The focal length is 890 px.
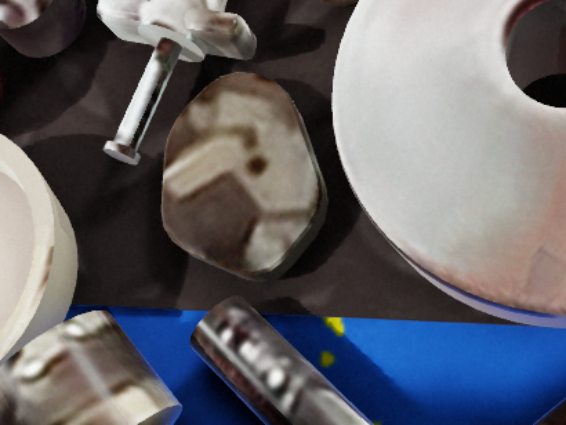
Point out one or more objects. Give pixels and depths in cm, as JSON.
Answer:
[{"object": "rounded metal block", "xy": [233, 221], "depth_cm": 23.1}, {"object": "steel camshaft", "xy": [105, 411], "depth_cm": 19.7}]

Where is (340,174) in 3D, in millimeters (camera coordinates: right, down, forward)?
(15, -10, 237)

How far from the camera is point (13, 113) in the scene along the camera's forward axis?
27.0cm

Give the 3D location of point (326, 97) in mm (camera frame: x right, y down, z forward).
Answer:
(12, -32, 245)

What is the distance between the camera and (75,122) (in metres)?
0.264

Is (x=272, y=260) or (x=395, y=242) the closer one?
(x=395, y=242)

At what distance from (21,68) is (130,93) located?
38 millimetres

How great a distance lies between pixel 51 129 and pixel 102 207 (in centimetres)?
3.2

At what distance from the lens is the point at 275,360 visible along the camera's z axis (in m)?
0.210

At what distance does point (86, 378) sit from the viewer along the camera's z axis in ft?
0.657

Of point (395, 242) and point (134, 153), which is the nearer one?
point (395, 242)

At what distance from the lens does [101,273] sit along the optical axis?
0.807 feet

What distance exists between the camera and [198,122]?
242 mm

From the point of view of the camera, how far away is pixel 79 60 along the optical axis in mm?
270

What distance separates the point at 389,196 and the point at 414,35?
3.9 centimetres

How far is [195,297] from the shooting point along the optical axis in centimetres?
23.7

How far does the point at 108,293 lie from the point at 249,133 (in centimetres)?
5.8
